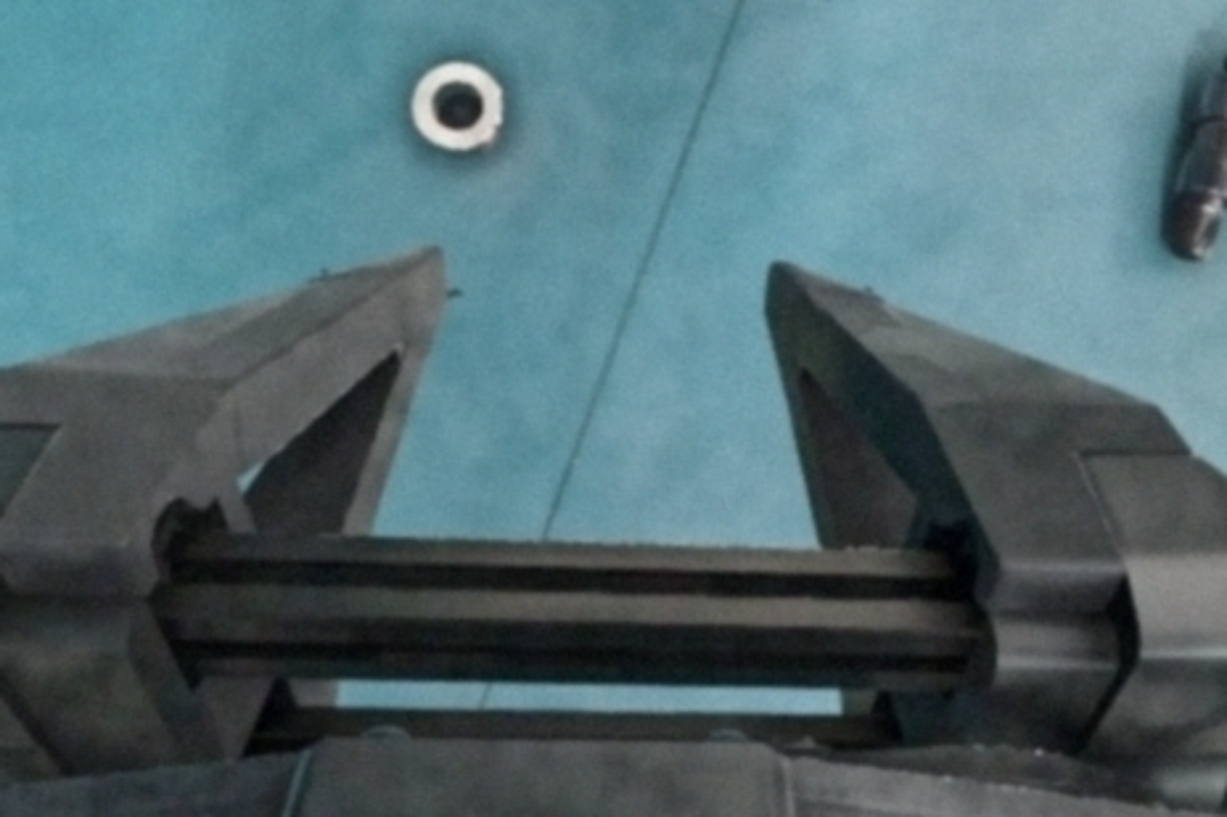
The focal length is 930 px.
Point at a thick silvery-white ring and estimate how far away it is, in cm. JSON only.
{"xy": [479, 141], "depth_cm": 26.4}
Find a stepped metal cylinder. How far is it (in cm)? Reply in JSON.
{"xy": [1215, 154], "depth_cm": 27.3}
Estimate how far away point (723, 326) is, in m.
0.272
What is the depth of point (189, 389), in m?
0.089
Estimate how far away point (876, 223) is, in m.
0.279
